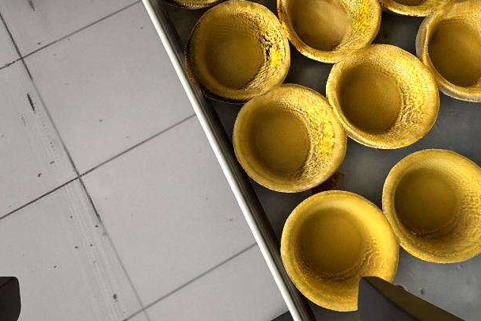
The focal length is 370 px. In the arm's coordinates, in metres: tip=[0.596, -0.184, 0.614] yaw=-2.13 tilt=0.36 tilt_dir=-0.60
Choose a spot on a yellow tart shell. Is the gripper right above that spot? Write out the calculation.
Yellow tart shell: at (479, 59)
Where the gripper would land: (198, 214)
Error right in the picture ≈ 0.181 m
Error up in the picture ≈ 0.114 m
Picture right, in the arm's axes = (cos(yaw), sin(yaw)) = (cos(-2.13), sin(-2.13)) = (-0.531, -0.848)
Picture up, in the arm's axes = (-sin(yaw), cos(yaw)) = (0.848, -0.531)
Move = error right · picture right + error up · picture up = 0.181 · (-0.531, -0.848) + 0.114 · (0.848, -0.531) = (0.001, -0.214) m
New position = tip + move = (0.596, -0.184) + (0.001, -0.214) = (0.597, -0.398) m
Distance to move = √(0.001² + (-0.214)²) = 0.214 m
Lined up (within 0.02 m)? 0.214 ≥ 0.02, so no
